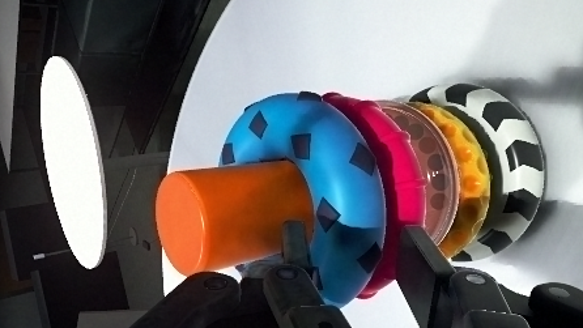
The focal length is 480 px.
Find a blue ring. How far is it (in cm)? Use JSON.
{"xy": [350, 191], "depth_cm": 17.0}
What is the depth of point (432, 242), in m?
0.15
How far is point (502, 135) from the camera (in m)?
0.25
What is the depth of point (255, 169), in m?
0.19
